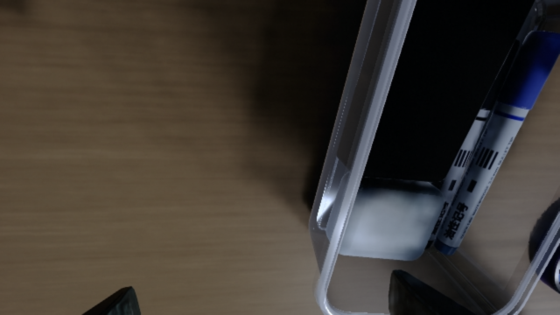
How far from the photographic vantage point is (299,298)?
244 millimetres

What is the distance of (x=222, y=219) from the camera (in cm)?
21.1

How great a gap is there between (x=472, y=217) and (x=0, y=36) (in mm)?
288

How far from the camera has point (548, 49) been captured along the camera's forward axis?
6.50 inches

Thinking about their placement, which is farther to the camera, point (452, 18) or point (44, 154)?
point (44, 154)

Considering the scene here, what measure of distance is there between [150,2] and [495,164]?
8.52 inches

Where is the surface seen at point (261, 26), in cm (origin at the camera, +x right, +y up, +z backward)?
(-1.0, 7.2, -17.4)

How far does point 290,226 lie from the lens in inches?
8.68

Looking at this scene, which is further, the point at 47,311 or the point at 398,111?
the point at 47,311

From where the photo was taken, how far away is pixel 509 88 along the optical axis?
179mm

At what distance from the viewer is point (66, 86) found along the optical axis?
171 millimetres

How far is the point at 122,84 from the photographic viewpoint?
17.4cm

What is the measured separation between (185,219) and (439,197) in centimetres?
16.1

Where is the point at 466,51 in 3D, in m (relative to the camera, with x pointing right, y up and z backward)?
(0.095, 0.054, -0.160)

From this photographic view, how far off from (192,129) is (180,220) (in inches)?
2.47

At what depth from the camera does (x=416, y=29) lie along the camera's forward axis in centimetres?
15.3

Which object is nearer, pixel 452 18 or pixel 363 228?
pixel 452 18

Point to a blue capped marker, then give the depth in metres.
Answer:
(528, 80), 0.172 metres
